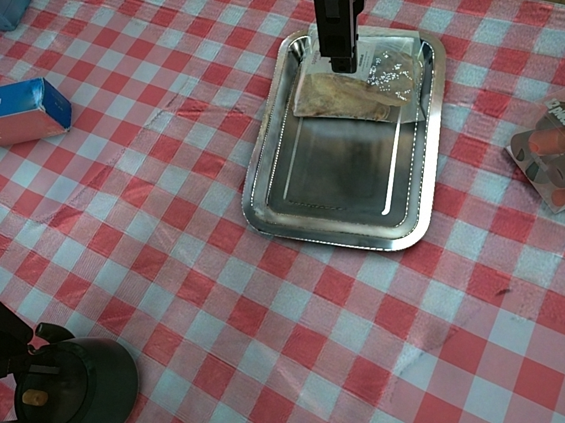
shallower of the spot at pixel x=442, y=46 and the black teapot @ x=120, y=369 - The black teapot @ x=120, y=369
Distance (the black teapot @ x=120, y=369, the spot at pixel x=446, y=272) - 302 mm
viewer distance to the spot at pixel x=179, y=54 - 551 mm
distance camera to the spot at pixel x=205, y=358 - 402 mm
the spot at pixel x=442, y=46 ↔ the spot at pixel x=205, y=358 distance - 398 mm
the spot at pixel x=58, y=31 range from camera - 611 mm
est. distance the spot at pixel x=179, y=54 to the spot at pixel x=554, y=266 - 474 mm
